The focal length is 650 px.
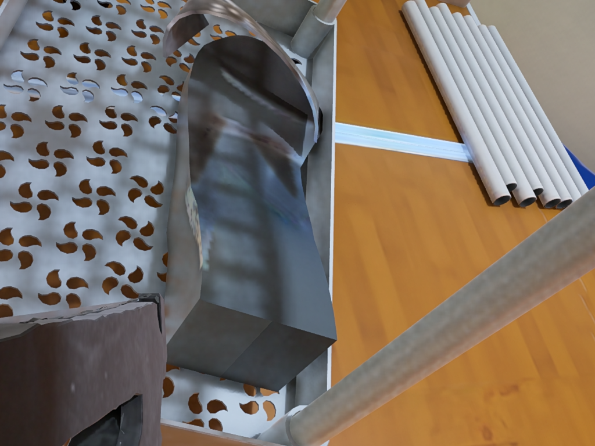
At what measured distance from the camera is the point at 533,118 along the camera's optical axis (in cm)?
64.4

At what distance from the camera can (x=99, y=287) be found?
0.299 metres

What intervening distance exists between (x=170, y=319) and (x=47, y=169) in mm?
103

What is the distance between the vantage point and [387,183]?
50.8 cm

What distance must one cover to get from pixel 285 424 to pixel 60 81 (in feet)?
0.738

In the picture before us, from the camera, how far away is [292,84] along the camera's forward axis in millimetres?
418

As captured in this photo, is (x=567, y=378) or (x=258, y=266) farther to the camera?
(x=567, y=378)

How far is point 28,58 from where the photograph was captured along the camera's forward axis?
0.416 m

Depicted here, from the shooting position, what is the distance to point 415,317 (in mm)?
441

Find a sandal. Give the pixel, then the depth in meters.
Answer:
[258, 302], 0.262 meters

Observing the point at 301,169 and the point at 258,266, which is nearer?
the point at 258,266

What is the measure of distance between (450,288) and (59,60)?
0.303 meters

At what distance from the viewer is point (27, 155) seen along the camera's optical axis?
32.2 cm

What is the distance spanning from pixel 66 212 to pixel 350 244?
204 mm

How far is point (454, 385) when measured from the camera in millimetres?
422

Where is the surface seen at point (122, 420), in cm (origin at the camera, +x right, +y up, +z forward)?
(-1.9, -2.1, 7.0)

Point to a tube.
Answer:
[507, 298]

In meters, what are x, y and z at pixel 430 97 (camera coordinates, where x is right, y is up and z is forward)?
(0.125, 0.118, 0.609)

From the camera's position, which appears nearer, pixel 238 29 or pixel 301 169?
pixel 301 169
